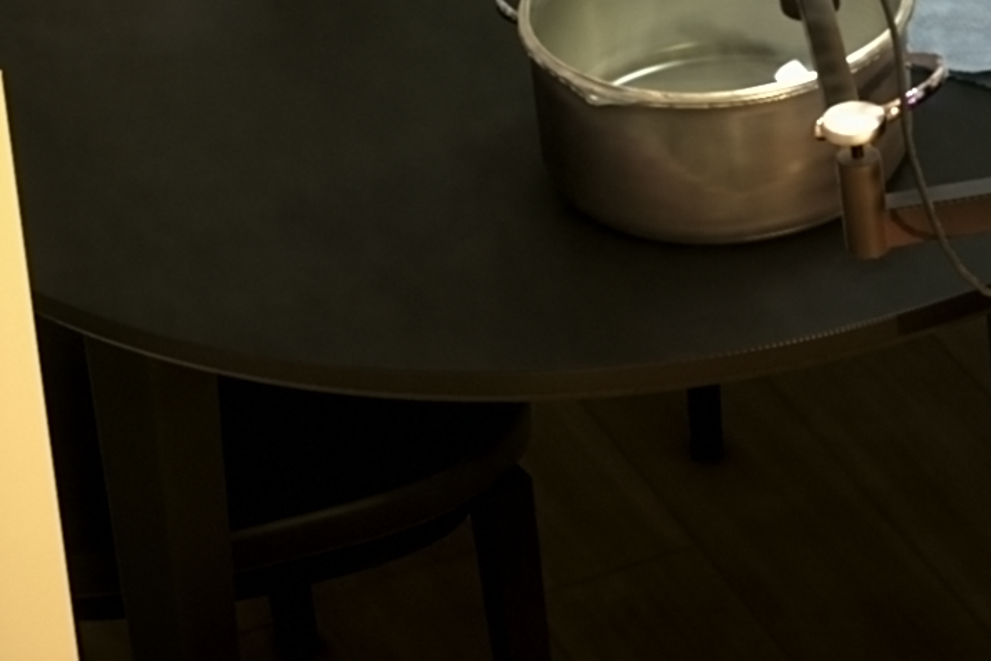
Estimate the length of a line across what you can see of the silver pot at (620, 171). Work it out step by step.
True span ~ 21.6 cm
Opposite edges: (531, 65), (837, 218)
Span in the image = sqrt((837 - 531)**2 + (218 - 65)**2) = 342 px
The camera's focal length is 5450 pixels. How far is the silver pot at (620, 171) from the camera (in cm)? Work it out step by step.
Depth = focal length * true span / span in the image = 5450 * 21.6 / 342 = 344.2 cm
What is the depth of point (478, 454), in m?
3.762
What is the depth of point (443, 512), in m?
3.751
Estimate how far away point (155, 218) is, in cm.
350.2
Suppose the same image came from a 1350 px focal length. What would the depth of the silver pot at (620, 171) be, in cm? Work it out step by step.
Depth = focal length * true span / span in the image = 1350 * 21.6 / 342 = 85.3 cm
